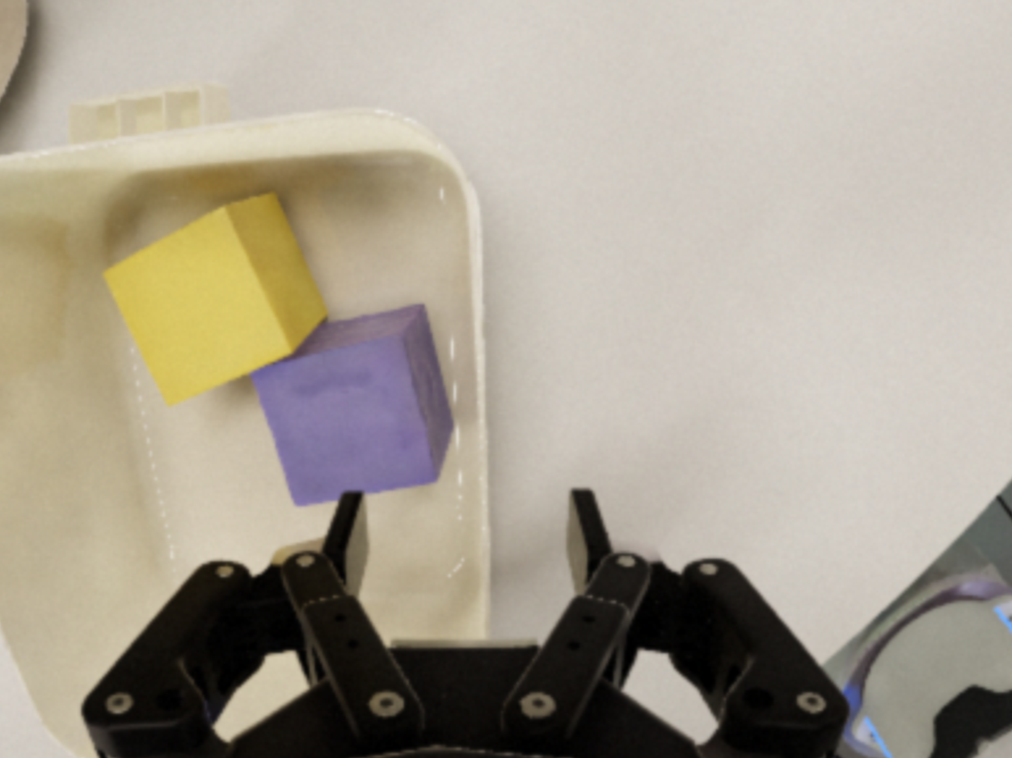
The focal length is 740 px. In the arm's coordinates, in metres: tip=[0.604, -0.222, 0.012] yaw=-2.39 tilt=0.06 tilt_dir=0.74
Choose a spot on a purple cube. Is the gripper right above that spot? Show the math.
Purple cube: at (378, 418)
Going straight down, the gripper lands at: (480, 420)
Offset right in the picture ≈ -0.037 m
Offset up in the picture ≈ 0.006 m
Picture right, in the arm's axes = (cos(yaw), sin(yaw)) = (cos(-2.39), sin(-2.39)) = (-0.731, -0.683)
Picture up, in the arm's axes = (-sin(yaw), cos(yaw)) = (0.683, -0.731)
Move = offset right × picture right + offset up × picture up = -0.037 × (-0.731, -0.683) + 0.006 × (0.683, -0.731) = (0.031, 0.021) m
New position = tip + move = (0.604, -0.222) + (0.031, 0.021) = (0.635, -0.201) m
Length of the move = √(0.031² + 0.021²) = 0.037 m
Lined up (within 0.02 m)? 0.037 ≥ 0.02, so no
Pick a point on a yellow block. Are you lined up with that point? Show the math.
Yellow block: at (232, 321)
Going straight down, the gripper lands at: (480, 420)
Offset right in the picture ≈ -0.092 m
Offset up in the picture ≈ 0.044 m
Picture right, in the arm's axes = (cos(yaw), sin(yaw)) = (cos(-2.39), sin(-2.39)) = (-0.731, -0.683)
Picture up, in the arm's axes = (-sin(yaw), cos(yaw)) = (0.683, -0.731)
Move = offset right × picture right + offset up × picture up = -0.092 × (-0.731, -0.683) + 0.044 × (0.683, -0.731) = (0.097, 0.031) m
New position = tip + move = (0.604, -0.222) + (0.097, 0.031) = (0.701, -0.191) m
Length of the move = √(0.097² + 0.031²) = 0.102 m
Lined up (within 0.02 m)? 0.102 ≥ 0.02, so no
